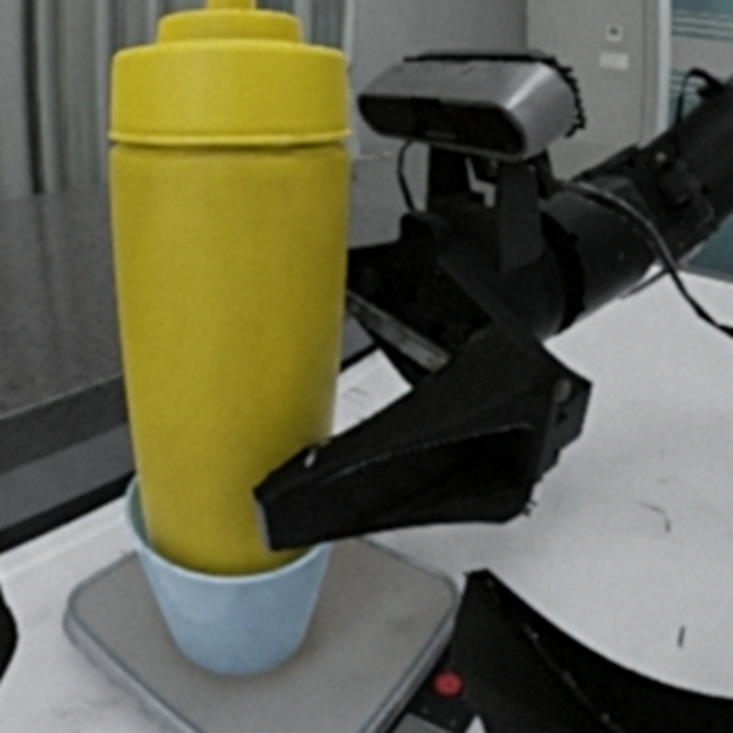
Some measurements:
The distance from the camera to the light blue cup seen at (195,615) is 16.4 centimeters.
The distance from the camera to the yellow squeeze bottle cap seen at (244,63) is 9.1 centimeters.
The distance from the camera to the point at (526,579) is 30.2 centimeters.
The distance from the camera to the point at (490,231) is 17.4 centimeters.
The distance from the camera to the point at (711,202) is 21.5 centimeters.
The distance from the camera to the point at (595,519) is 34.6 centimeters.
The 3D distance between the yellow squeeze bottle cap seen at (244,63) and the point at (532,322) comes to 13.6 centimeters.
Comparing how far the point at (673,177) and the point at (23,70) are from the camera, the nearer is the point at (673,177).
